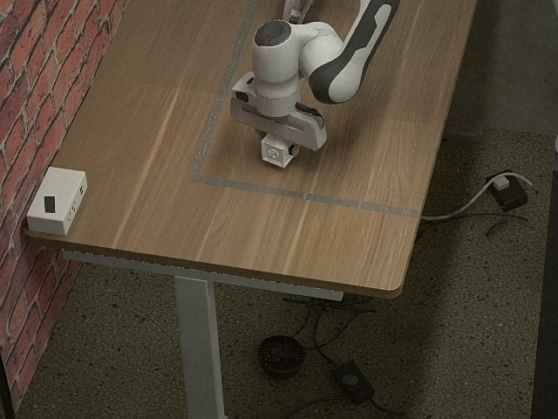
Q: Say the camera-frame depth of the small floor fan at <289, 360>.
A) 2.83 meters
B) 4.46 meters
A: B
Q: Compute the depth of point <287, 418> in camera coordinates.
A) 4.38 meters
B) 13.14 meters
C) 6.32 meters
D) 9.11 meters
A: A
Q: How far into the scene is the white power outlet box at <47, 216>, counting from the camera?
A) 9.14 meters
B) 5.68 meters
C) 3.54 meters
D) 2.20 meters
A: C
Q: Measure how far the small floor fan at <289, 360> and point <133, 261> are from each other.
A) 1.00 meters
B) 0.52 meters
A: A
